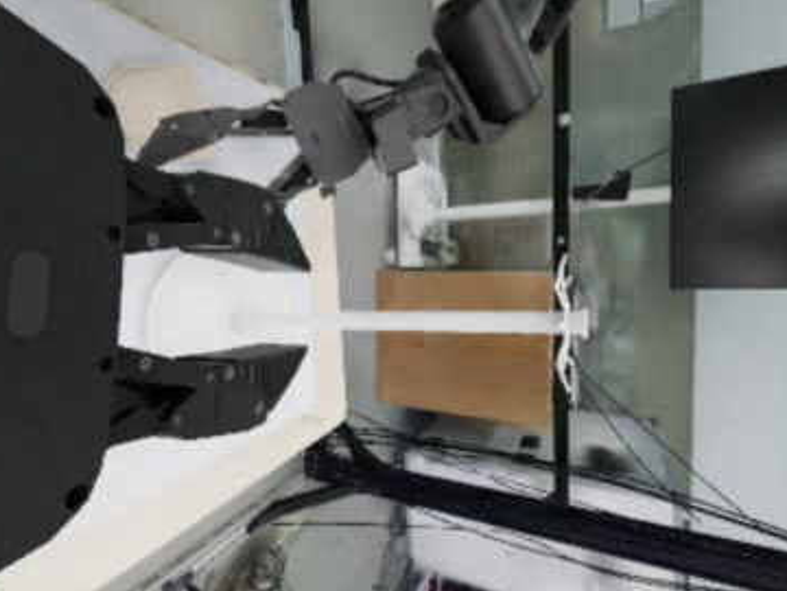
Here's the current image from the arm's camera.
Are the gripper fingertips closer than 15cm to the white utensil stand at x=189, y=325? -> Nope
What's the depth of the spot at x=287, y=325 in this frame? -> Approximately 44.3cm
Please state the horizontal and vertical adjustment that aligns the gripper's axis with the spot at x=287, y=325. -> Left: 10.3cm and down: 1.5cm
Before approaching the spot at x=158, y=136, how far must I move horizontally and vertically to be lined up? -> Left: 14.3cm and up: 13.8cm
